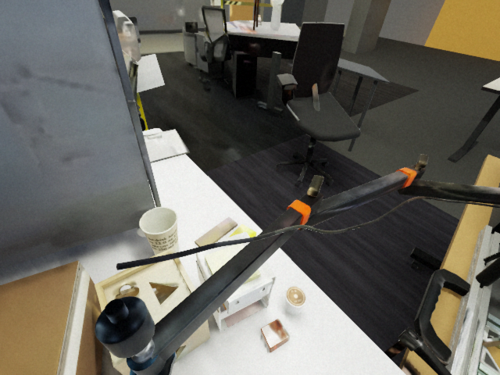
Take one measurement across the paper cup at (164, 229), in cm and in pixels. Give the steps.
True span ≈ 7.0 cm
Edge pixels: (144, 232), (177, 228)
Span in the image = √((177 − 144)² + (232 − 228)²) = 33 px
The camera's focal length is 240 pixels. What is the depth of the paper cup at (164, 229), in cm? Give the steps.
Distance from the camera = focal length × true span / span in the image = 240 × 7.0 / 33 = 50.9 cm
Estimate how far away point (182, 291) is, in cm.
42.2
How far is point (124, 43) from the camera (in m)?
1.231
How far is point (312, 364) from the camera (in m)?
0.464
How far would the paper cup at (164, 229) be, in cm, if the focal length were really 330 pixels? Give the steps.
Distance from the camera = focal length × true span / span in the image = 330 × 7.0 / 33 = 70.0 cm
